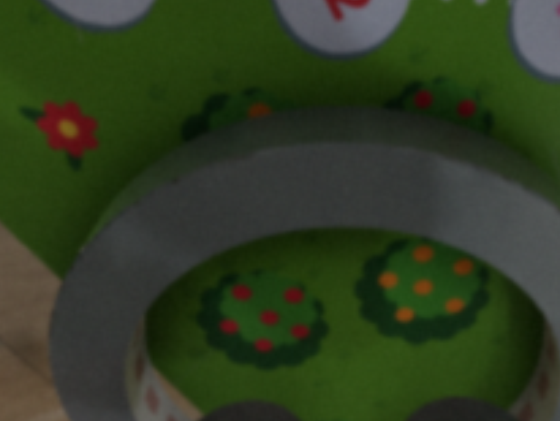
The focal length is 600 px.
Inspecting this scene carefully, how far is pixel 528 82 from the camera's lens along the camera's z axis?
0.094 metres

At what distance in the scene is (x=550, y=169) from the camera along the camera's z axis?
3.97 inches

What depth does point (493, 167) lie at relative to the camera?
88 millimetres

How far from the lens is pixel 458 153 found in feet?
0.289

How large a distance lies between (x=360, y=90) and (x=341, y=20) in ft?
0.036

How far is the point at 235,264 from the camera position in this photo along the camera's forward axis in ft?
0.388

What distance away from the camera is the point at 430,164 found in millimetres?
87

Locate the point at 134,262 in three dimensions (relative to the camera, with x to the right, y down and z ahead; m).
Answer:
(-0.023, 0.009, 0.102)

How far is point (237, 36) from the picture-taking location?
0.096 meters

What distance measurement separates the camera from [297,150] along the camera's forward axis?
88mm

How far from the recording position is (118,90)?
10.2cm

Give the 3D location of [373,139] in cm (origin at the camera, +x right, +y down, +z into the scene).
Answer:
(1.4, -1.0, 8.8)

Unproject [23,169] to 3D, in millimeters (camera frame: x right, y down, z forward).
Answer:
(-43, -6, 112)
